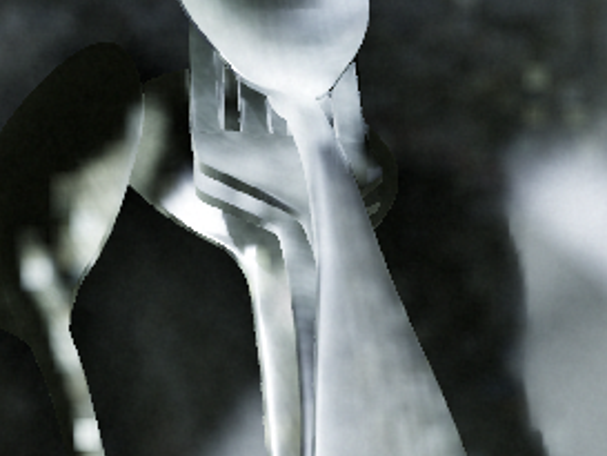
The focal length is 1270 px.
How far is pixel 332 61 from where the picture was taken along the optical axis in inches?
6.36

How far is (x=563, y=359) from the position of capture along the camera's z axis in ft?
0.626

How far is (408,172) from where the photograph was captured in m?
0.209

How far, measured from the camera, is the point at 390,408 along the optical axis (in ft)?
0.352

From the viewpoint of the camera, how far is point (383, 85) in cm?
21.4

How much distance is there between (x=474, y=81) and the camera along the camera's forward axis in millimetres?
211

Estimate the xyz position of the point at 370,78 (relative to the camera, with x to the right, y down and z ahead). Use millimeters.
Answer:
(11, -25, 214)

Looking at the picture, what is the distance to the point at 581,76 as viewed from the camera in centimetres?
20.3

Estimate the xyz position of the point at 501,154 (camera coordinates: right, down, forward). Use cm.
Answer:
(3.3, -1.2, 21.0)

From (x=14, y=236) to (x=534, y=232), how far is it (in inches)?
3.24

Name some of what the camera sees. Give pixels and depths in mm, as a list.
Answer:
- large spoon (63, 154): 175 mm

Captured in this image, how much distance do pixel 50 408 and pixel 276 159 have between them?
0.051 m

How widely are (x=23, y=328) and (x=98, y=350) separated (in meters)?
0.016

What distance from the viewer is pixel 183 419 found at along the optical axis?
17.9cm
